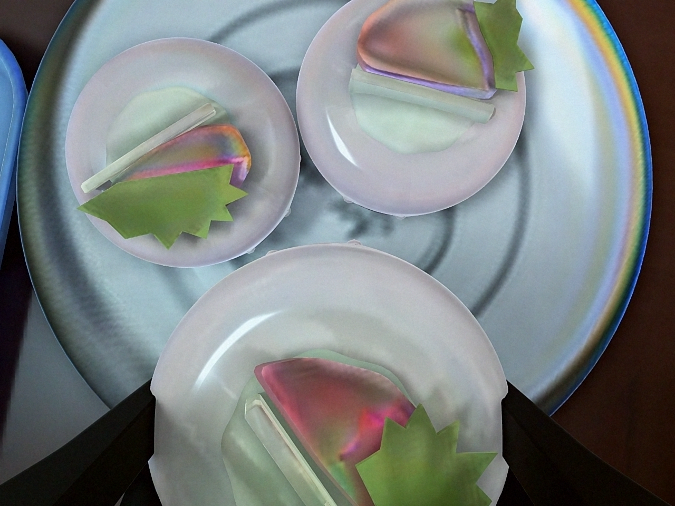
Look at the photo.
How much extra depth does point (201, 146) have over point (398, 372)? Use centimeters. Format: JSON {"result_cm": 4.7}
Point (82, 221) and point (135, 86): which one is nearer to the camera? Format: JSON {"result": "point (135, 86)"}
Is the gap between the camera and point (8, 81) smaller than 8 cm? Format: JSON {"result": false}
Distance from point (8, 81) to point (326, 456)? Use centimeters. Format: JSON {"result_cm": 18.6}
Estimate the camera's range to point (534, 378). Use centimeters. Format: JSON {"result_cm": 16.8}
